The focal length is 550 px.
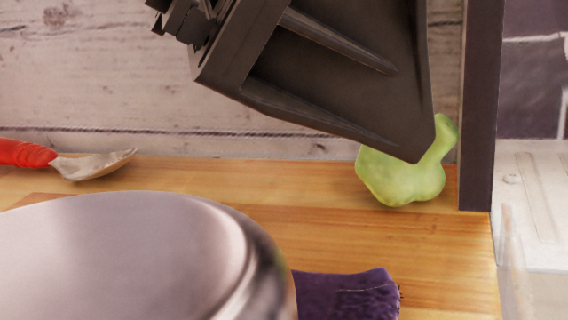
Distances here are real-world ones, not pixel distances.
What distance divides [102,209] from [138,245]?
0.023m

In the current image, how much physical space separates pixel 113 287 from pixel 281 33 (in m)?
0.083

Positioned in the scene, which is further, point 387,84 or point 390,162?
point 390,162

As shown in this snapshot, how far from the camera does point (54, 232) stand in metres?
0.115

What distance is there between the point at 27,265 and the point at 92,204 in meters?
0.027

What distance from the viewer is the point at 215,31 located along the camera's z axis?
0.134 meters

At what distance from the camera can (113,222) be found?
11.8 centimetres

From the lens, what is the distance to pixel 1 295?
0.306ft

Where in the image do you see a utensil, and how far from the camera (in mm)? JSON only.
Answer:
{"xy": [82, 168], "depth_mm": 276}

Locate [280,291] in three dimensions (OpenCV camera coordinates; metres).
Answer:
(-0.001, 0.022, 0.095)

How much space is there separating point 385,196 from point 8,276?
5.51 inches

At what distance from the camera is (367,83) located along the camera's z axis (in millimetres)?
163

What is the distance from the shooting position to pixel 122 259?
0.102 m

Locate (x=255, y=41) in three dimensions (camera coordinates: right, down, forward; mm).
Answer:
(-7, -28, 130)

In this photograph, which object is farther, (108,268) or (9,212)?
(9,212)

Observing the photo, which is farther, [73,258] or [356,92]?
[356,92]

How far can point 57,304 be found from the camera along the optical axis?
0.293ft

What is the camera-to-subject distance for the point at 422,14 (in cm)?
15.0
